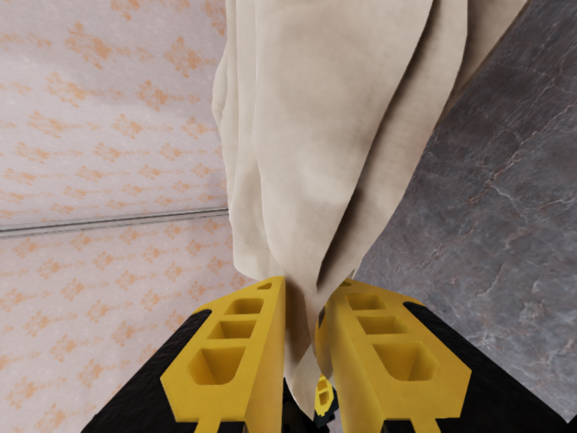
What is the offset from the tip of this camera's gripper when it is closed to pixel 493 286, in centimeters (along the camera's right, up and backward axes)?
(15.9, -2.6, -7.6)

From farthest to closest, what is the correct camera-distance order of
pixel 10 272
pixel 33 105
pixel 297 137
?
pixel 10 272 > pixel 33 105 > pixel 297 137

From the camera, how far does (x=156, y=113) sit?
1.392 ft

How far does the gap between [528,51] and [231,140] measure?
8.73 inches

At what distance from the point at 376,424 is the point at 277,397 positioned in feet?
0.129

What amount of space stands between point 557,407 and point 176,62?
574mm

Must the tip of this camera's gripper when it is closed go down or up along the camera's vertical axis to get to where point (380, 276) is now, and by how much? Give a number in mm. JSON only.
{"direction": "down", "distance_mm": 51}

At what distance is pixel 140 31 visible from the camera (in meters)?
0.313

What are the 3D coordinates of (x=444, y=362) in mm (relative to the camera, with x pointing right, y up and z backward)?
(30, -29, -42)

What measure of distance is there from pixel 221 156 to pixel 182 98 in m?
0.174

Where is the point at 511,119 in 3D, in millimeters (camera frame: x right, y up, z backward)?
(158, 69, -152)

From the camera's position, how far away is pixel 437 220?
21.1 centimetres

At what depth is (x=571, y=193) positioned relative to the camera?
0.131 m

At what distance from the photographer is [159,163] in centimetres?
53.9

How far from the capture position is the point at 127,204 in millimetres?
651

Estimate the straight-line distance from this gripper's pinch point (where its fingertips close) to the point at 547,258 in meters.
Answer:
0.172

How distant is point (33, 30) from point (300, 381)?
50.8 cm

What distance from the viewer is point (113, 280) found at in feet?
2.053

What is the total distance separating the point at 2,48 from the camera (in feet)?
0.962

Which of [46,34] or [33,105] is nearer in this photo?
[46,34]

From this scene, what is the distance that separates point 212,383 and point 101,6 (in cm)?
45.1

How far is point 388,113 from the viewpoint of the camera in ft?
0.199

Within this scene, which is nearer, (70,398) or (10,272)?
(70,398)

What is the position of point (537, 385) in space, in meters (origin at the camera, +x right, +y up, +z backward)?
(0.179, -0.122, -0.155)

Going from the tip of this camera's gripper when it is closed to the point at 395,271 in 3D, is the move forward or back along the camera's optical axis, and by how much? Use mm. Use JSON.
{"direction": "forward", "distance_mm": 171}

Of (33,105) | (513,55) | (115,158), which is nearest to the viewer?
(513,55)

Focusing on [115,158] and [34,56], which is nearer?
[34,56]
